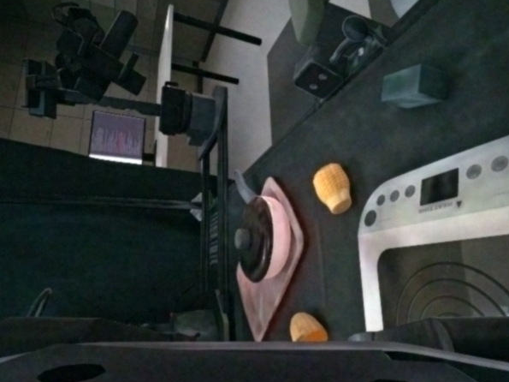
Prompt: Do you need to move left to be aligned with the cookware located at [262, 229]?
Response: Yes

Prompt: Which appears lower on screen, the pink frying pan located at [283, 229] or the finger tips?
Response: The finger tips

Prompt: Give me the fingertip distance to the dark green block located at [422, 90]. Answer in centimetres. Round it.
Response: 19cm

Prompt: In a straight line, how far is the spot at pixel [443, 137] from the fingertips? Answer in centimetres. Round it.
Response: 19cm

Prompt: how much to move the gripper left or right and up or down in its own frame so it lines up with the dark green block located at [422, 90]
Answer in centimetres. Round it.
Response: Right by 10cm, up by 14cm

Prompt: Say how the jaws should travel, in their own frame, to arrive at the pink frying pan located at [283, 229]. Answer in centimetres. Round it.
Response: Right by 0cm, up by 4cm, forward by 27cm

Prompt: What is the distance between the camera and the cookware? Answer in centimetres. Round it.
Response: 41cm

